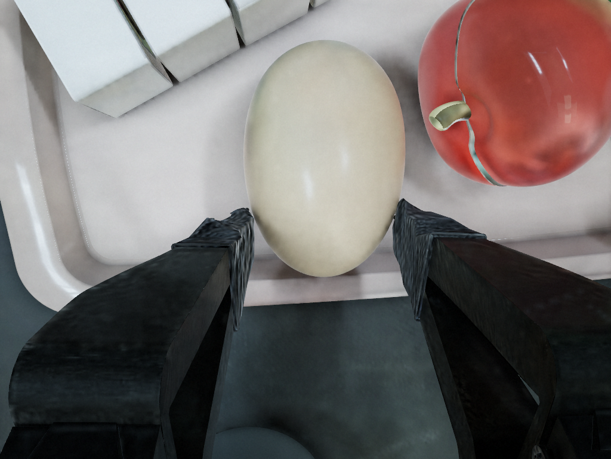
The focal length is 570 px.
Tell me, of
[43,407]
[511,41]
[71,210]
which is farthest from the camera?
[71,210]

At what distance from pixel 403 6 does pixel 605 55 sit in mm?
68

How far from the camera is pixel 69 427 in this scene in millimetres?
75

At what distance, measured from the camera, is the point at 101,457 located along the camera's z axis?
0.071 meters

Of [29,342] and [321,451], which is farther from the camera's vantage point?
[321,451]

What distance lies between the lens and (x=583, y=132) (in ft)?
0.439

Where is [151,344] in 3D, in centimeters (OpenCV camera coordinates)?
(-2.1, 1.6, 7.8)

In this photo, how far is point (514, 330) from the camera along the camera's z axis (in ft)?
0.283

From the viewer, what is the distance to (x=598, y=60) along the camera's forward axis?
13.0 centimetres

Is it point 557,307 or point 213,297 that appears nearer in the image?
point 557,307

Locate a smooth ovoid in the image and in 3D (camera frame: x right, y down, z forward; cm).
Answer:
(314, 217), at (0.2, -0.3, 13.3)

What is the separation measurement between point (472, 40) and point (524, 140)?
2.7cm

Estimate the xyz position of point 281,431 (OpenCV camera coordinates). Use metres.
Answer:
(-0.008, 0.067, 0.190)

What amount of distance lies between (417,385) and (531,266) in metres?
0.100

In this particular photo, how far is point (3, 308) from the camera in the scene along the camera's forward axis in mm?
182

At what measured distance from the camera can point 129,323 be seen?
0.274ft

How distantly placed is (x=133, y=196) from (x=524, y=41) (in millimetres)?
118

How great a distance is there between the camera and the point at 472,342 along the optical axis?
12.1 cm
